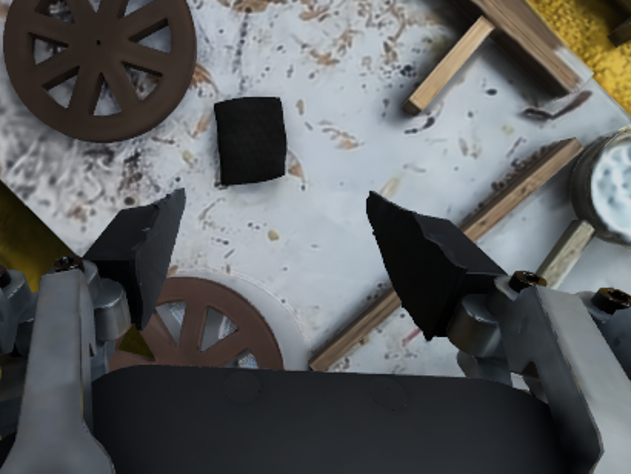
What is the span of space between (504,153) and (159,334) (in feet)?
0.856

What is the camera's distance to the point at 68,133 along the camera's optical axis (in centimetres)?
19.0

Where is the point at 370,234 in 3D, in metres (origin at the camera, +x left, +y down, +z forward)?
(-0.031, -0.002, 0.240)

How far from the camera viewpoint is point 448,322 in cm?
8.7

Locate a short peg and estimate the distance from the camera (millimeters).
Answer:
(434, 77), 237 millimeters

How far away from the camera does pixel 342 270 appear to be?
0.236 m

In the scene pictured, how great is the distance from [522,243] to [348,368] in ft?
0.474

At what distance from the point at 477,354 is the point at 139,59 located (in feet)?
0.787

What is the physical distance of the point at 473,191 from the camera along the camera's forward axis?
0.836 feet

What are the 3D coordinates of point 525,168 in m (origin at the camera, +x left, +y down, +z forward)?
(-0.133, -0.046, 0.262)

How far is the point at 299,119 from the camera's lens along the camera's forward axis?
23.0 centimetres

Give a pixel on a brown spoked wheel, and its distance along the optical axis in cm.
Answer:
[99, 56], 19.4 cm

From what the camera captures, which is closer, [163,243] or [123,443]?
[123,443]

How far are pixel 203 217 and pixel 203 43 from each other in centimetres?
12.0

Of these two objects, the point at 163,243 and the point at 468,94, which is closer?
the point at 163,243

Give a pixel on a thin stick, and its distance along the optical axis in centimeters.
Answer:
(548, 166), 25.2 centimeters

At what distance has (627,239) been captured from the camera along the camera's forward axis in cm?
26.5

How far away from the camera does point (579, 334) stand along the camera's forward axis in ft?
0.180

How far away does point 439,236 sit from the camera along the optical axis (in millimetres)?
94

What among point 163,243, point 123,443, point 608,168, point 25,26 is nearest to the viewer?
point 123,443
